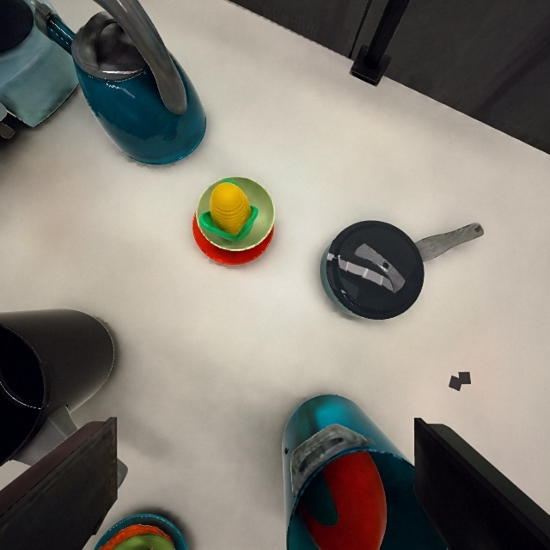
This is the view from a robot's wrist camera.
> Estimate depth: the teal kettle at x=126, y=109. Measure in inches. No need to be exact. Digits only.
7
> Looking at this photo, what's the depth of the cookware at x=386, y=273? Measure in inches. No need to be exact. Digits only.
7
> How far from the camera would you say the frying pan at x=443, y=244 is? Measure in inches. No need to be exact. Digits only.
8
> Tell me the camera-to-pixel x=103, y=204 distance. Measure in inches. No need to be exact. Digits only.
9
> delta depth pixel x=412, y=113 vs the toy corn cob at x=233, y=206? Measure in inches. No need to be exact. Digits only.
4
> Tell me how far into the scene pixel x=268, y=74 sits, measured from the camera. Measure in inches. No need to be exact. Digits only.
10
